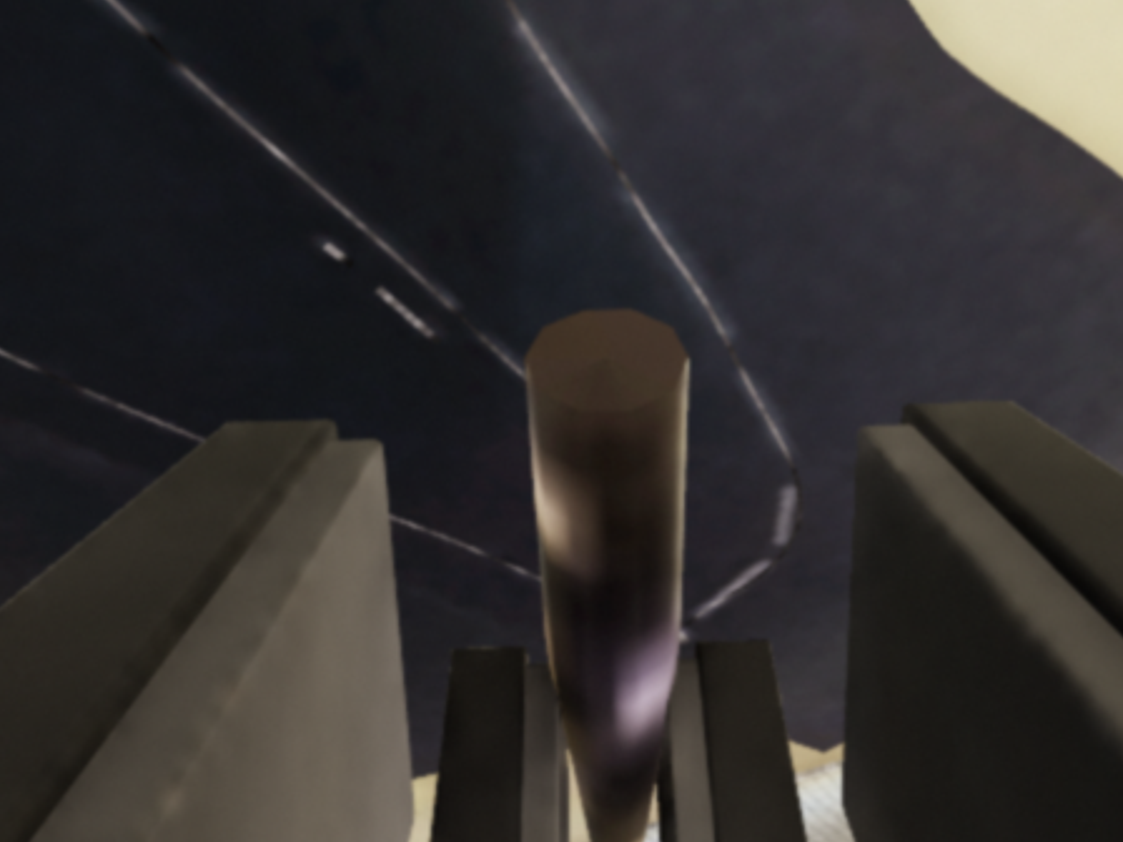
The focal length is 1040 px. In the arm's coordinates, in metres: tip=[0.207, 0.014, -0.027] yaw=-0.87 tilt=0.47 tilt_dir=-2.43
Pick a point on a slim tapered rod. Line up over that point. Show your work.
Slim tapered rod: pixel (600, 600)
Spot straight below the gripper: (619, 532)
Offset right in the image ≈ -0.001 m
Offset up in the image ≈ -0.008 m
Image right, in the arm's axes = (cos(yaw), sin(yaw)) = (cos(-0.87), sin(-0.87)) = (0.645, -0.764)
Image up, in the arm's axes = (-sin(yaw), cos(yaw)) = (0.764, 0.645)
Move = offset right × image right + offset up × image up = -0.001 × (0.645, -0.764) + (-0.008) × (0.764, 0.645) = (-0.007, -0.004) m
New position = tip + move = (0.207, 0.014) + (-0.007, -0.004) = (0.200, 0.010) m
Distance to move = √((-0.007)² + (-0.004)²) = 0.008 m
Lined up already (within 0.02 m)? 0.008 < 0.02, so yes
